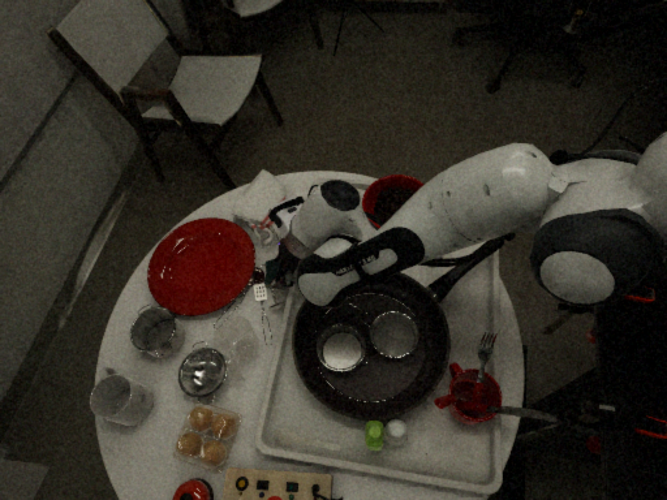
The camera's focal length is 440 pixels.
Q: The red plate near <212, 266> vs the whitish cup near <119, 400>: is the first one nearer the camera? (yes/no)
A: No
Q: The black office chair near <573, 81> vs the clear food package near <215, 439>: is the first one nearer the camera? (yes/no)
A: No
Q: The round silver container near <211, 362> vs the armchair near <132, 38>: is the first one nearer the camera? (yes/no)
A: Yes
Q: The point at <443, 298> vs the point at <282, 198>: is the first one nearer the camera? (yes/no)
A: Yes
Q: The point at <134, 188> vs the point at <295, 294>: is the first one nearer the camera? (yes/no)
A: No
